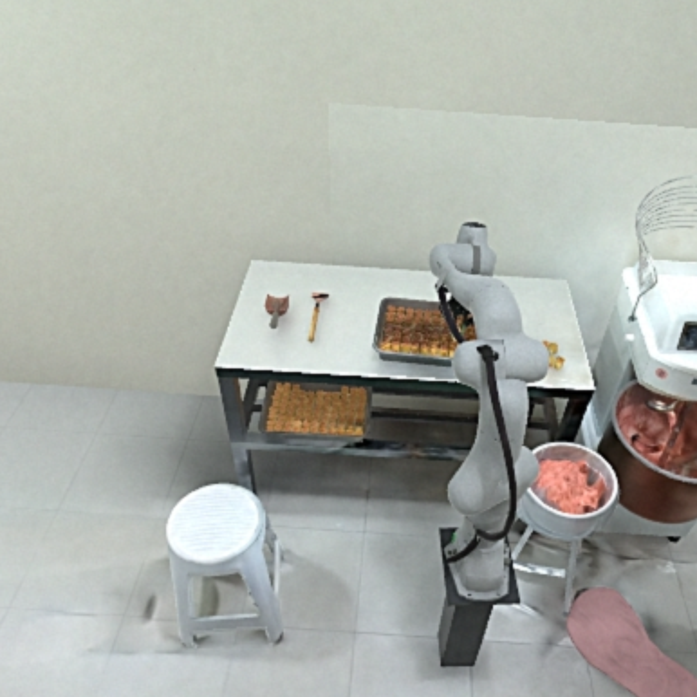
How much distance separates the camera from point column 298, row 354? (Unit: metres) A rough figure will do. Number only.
2.1
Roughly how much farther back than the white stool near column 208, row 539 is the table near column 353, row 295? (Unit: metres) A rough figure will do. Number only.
0.4
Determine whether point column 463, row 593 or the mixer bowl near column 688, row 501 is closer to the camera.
point column 463, row 593
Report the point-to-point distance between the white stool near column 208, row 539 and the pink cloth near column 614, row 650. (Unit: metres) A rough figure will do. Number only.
1.4
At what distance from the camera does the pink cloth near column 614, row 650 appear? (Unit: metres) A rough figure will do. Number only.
2.2
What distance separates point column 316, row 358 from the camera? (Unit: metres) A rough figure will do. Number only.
2.1
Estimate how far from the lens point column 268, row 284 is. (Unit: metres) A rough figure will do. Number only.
2.4
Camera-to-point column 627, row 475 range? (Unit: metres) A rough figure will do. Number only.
2.1
